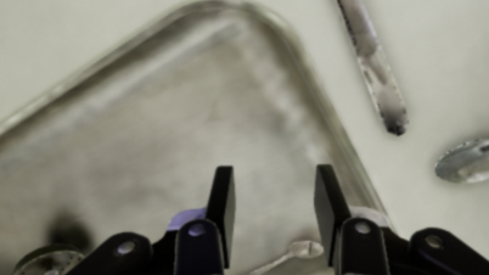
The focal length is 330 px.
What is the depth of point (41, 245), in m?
0.415
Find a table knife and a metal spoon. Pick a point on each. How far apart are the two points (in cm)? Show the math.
Table knife: at (370, 49), depth ≈ 17.4 cm
Metal spoon: at (303, 247), depth ≈ 44.7 cm
Offset in the image plane ≈ 18.8 cm
Depth offset = 44.7 - 17.4 = 27.3 cm
Total distance = √(offset in the image plane² + depth offset²) = √(18.8² + 27.3²) = 33.1 cm
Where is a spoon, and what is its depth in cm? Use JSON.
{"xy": [483, 153], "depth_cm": 21.8}
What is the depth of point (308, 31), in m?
0.171
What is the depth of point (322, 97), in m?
0.210
